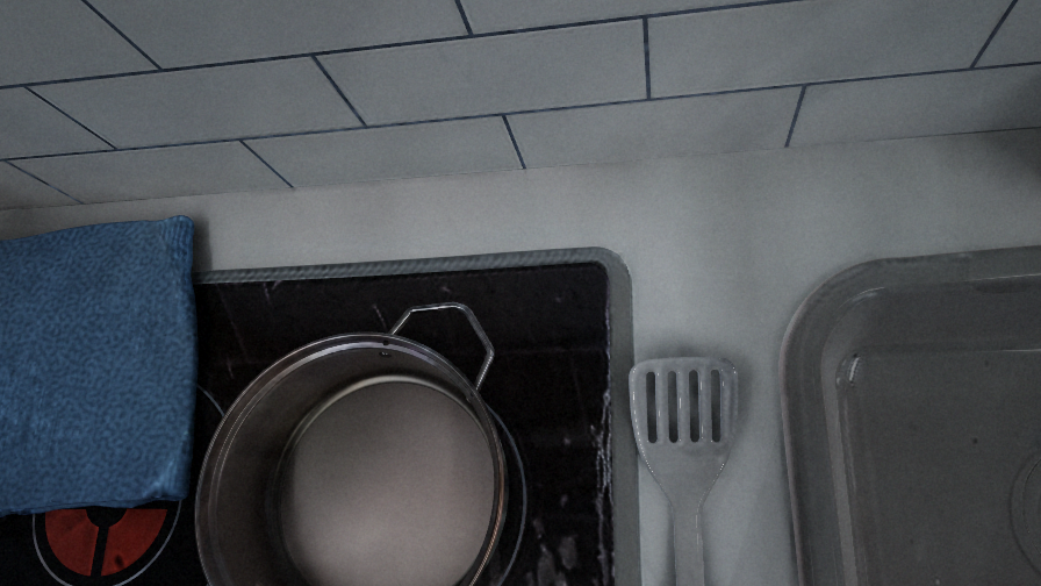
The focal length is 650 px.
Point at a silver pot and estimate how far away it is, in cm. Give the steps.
Location: (365, 542)
Opposite edges: (194, 506), (507, 472)
Span in pixels = √((507 − 194)² + (506 − 472)²) = 315 px
Actual span ≈ 10.1 cm
Distance from the camera = focal length × actual span / span in pixels = 650 × 10.1 / 315 = 20.8 cm
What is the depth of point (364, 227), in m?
0.262
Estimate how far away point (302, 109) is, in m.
0.222
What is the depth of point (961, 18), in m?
0.182
